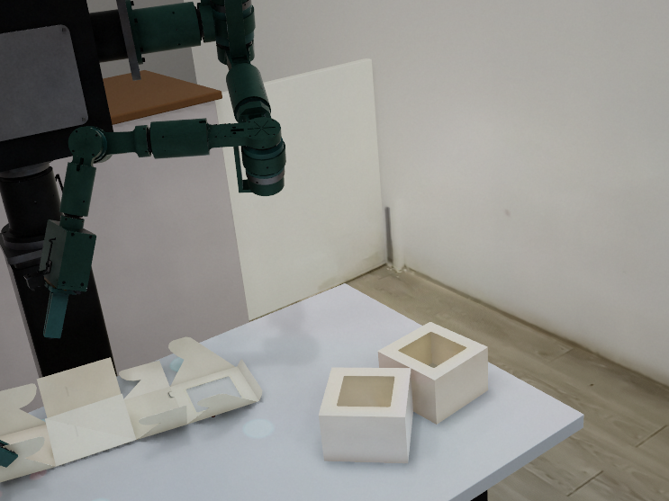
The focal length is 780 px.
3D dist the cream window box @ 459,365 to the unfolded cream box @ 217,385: 0.42m.
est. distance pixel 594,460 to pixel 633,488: 0.14m.
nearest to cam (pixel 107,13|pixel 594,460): Pixel 107,13.
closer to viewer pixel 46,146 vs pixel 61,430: Pixel 61,430.
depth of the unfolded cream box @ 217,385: 1.33m.
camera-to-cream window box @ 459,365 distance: 1.18m.
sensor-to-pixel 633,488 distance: 2.17m.
